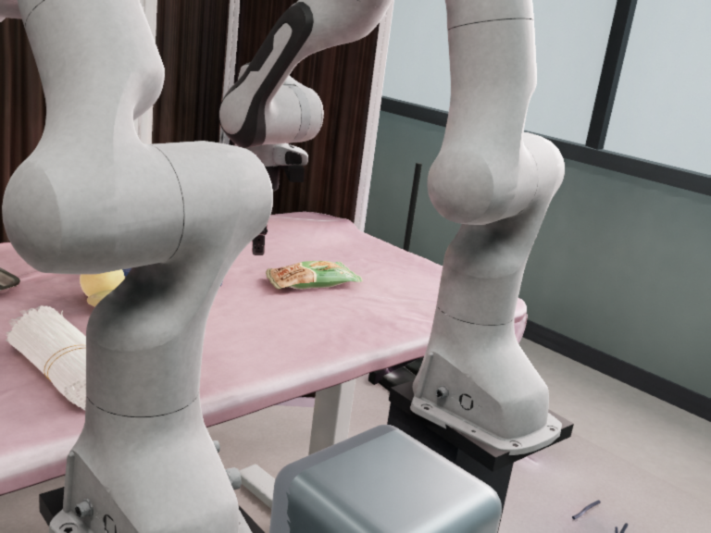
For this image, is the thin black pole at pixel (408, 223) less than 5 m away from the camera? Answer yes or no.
yes

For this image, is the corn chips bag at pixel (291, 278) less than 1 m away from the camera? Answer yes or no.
no

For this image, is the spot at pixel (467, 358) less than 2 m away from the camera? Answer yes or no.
yes

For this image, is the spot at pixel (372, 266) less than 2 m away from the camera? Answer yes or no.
yes

